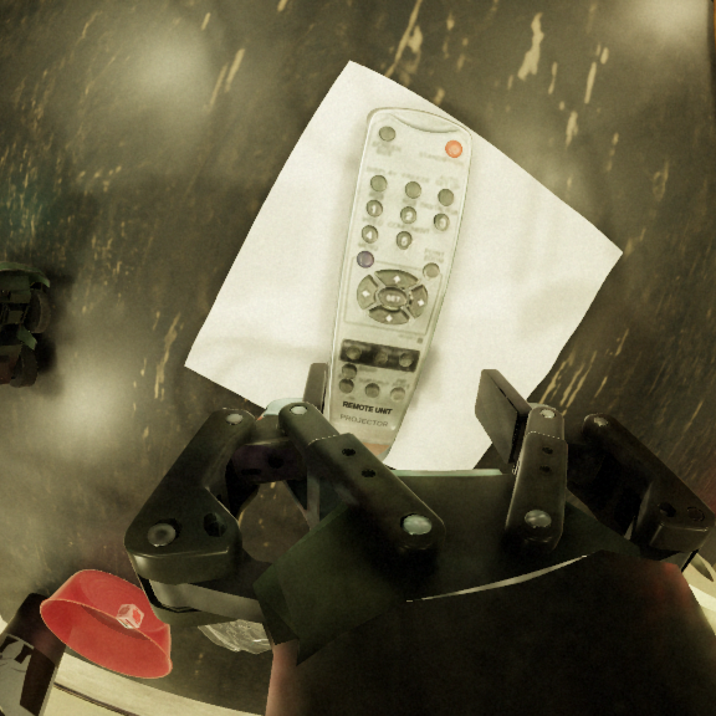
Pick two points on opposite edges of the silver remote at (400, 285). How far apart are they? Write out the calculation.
Real size ≈ 4.6 cm
Opposite edges: (339, 274), (444, 293)
Size in pixels = √((444 - 339)² + (293 - 274)²) = 107 px
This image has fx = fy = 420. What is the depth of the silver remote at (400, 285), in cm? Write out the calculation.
Depth = focal length × real size / size in pixels = 420 × 4.6 / 107 = 18.1 cm
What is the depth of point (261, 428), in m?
0.12
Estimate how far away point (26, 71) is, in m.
0.14
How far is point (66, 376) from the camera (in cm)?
20.7
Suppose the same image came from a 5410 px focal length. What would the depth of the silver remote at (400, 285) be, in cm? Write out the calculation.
Depth = focal length × real size / size in pixels = 5410 × 4.6 / 107 = 232.6 cm
